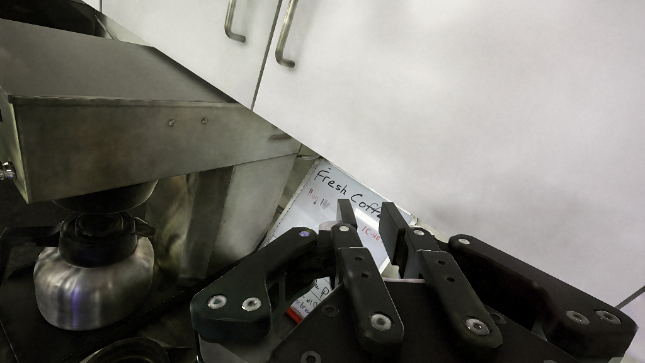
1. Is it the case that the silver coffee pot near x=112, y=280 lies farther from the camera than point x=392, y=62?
Yes
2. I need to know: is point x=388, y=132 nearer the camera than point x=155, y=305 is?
Yes
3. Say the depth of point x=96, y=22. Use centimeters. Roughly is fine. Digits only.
110
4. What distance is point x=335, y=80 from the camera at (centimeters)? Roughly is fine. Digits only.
28
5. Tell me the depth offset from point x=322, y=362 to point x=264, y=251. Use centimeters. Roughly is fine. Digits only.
4
